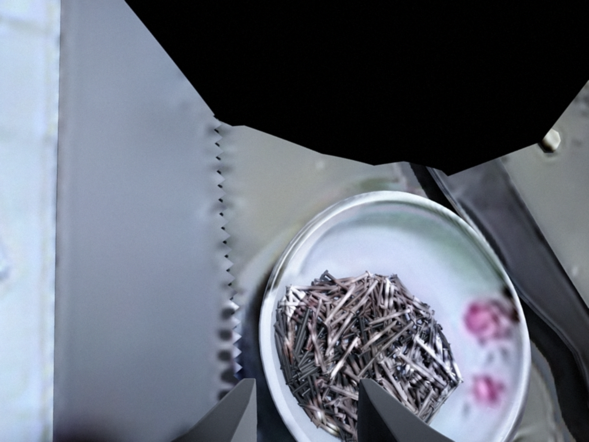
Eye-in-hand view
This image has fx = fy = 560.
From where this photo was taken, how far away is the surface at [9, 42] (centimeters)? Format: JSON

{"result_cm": 18.2}

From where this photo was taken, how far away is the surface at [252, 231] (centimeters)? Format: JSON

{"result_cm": 20.9}

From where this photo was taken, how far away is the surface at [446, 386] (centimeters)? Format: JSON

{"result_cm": 21.5}

